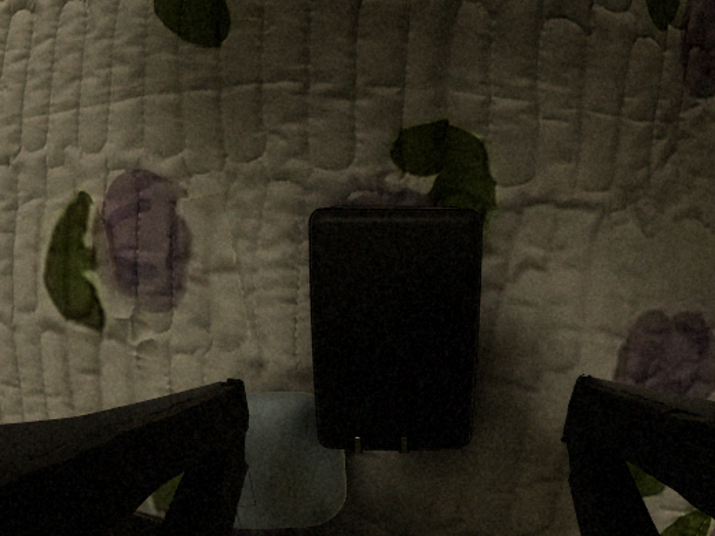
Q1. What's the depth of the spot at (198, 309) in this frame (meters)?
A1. 0.148m or so.

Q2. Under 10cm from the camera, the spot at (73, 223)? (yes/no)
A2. No.

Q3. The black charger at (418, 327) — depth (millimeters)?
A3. About 106mm.

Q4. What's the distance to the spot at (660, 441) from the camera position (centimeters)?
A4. Estimated at 4.1cm.

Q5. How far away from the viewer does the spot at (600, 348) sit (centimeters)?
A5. It's roughly 12.9cm from the lens.

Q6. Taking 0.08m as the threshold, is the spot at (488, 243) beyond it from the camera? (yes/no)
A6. Yes.

